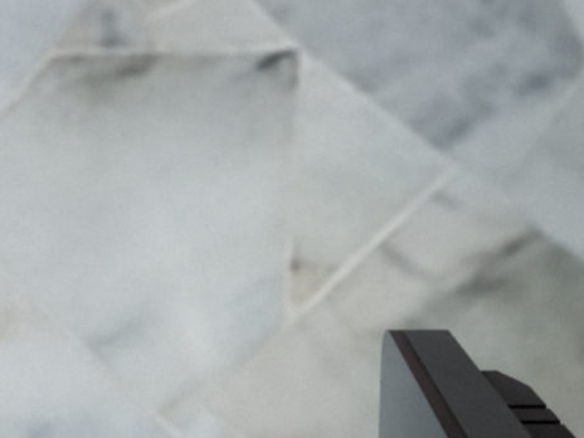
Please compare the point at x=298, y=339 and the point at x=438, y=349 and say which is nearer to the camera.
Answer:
The point at x=438, y=349
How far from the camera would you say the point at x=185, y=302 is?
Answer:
Approx. 85.8 cm
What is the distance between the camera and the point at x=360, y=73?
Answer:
Approx. 83.0 cm
